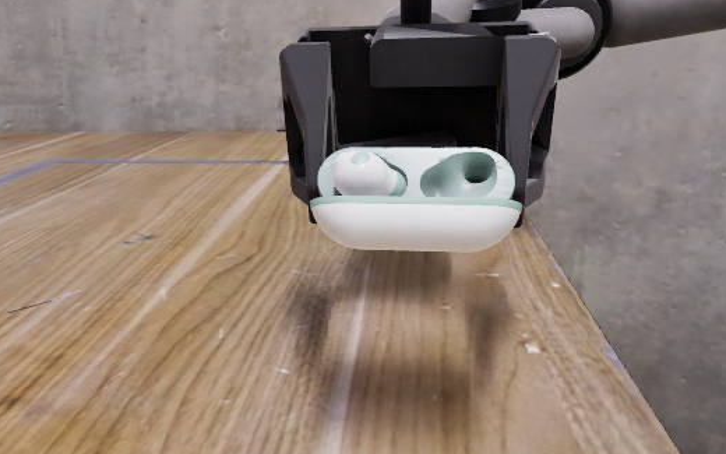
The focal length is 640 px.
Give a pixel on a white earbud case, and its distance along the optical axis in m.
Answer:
(426,217), 0.175 m

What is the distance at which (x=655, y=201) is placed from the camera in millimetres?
889

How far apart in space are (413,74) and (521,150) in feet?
0.224

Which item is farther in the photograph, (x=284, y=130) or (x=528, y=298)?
(x=284, y=130)

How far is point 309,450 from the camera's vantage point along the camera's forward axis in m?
0.212

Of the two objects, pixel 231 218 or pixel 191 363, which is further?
pixel 231 218

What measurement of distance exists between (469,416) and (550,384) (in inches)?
1.61

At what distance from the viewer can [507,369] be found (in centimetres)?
26.5

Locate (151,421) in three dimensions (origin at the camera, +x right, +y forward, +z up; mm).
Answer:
(-75, 225, -69)

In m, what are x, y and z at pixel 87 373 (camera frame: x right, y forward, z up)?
(-0.113, 0.255, -0.060)

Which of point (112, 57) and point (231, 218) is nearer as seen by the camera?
point (231, 218)

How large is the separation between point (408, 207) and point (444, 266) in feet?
0.677

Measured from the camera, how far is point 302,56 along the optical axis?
9.61 inches

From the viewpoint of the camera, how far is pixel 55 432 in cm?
21.7

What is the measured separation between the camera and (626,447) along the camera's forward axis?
0.716 feet

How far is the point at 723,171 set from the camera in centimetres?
87.2

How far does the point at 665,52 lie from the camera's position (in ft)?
2.739

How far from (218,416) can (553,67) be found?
0.174 metres
